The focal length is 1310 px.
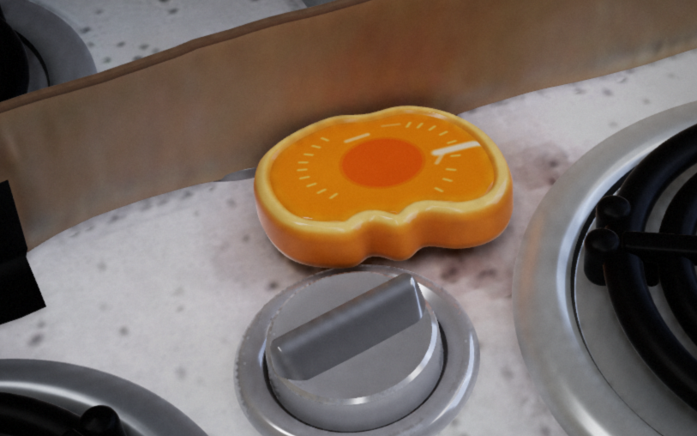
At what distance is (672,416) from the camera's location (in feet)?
0.892

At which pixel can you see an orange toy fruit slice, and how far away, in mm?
[440, 196], 303 mm

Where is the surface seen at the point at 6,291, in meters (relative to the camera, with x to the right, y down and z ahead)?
(-0.084, 0.018, 0.321)

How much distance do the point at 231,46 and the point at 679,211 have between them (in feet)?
0.368

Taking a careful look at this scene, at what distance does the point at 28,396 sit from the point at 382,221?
0.290 ft

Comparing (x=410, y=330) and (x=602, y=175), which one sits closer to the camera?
(x=410, y=330)

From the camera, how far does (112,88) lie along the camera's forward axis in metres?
0.311

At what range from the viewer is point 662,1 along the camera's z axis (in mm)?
342

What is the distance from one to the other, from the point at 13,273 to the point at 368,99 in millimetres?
99

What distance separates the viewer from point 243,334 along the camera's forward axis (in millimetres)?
299

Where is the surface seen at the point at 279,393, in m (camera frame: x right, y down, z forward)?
(-0.015, 0.038, 0.285)

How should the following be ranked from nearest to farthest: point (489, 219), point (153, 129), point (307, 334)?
point (307, 334) → point (489, 219) → point (153, 129)

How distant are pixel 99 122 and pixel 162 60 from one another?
2.2cm

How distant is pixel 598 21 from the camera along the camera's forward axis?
1.114ft

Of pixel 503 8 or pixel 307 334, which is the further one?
pixel 503 8

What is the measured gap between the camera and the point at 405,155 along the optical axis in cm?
31.7

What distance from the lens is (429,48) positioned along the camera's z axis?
0.331 metres

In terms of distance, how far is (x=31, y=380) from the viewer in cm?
29.4
